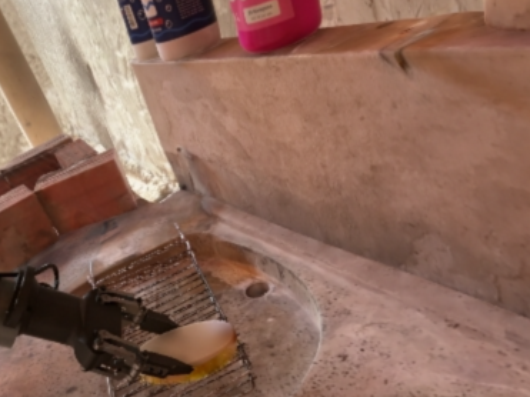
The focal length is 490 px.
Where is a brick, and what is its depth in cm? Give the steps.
Position in the image: (105, 187)
Opposite edges: (72, 164), (95, 222)
Size in the image = √((95 - 72)² + (222 - 164)²) = 62 px
Physical size ≈ 13.4 cm
Depth = focal length · physical size / size in the image = 490 · 13.4 / 62 = 105.9 cm
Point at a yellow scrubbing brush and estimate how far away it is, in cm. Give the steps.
Position in the image: (205, 353)
Opposite edges: (180, 327), (196, 379)
Size in the image = √((196 - 180)² + (379 - 327)²) = 54 px
Physical size ≈ 6.0 cm
Depth = focal length · physical size / size in the image = 490 · 6.0 / 54 = 54.4 cm
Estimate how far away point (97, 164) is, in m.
1.02
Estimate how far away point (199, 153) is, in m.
0.88
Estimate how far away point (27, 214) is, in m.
1.00
